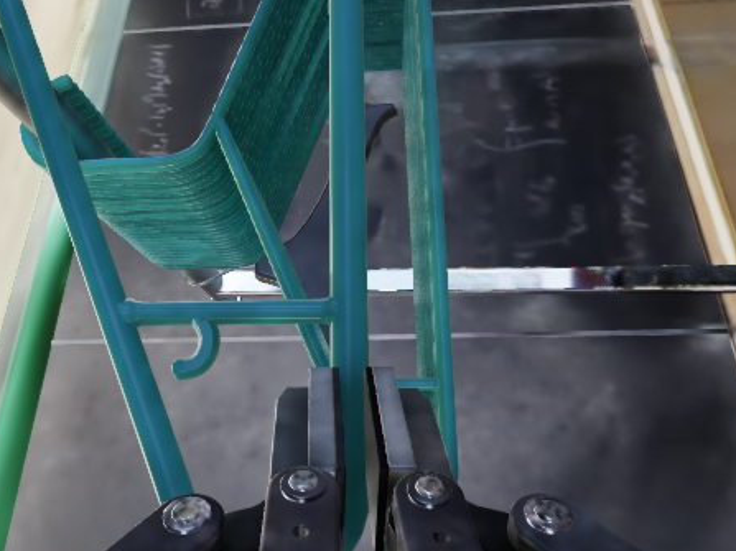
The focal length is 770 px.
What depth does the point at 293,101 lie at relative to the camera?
0.549 meters

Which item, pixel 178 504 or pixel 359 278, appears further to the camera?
pixel 359 278

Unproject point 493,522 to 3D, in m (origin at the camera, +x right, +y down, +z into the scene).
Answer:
(0.021, 0.041, 0.132)

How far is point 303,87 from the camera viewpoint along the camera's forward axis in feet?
1.841

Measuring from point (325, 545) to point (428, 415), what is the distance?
0.157ft

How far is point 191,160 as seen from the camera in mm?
412

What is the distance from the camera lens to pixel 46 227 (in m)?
1.914

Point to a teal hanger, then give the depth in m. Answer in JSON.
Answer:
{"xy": [155, 443], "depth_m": 0.169}

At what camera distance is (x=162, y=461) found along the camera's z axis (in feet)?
0.552

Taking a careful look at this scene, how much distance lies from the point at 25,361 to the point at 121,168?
148.4 centimetres

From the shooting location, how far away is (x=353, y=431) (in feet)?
0.555

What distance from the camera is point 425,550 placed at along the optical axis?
0.388 ft

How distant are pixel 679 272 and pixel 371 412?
713 mm

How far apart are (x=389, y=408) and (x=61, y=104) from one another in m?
0.319

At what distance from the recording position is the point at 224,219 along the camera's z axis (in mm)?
511

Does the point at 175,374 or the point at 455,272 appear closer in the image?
the point at 175,374

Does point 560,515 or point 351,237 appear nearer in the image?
point 560,515

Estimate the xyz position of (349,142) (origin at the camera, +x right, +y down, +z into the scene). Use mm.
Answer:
(-4, -32, 184)
